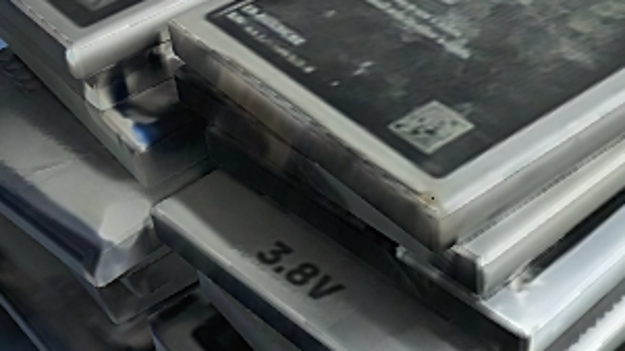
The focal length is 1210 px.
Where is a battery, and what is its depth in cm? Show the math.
Pixel: (329, 314)
Edge pixels: (292, 342), (354, 253)
Size in the image = sqrt((354 - 292)^2 + (342 - 253)^2) = 108 px
Real size ≈ 1.3 cm
Distance from the camera = focal length * real size / size in the image = 1210 * 1.3 / 108 = 14.6 cm
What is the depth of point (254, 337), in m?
0.155
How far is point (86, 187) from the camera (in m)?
0.163
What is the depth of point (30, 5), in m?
0.161
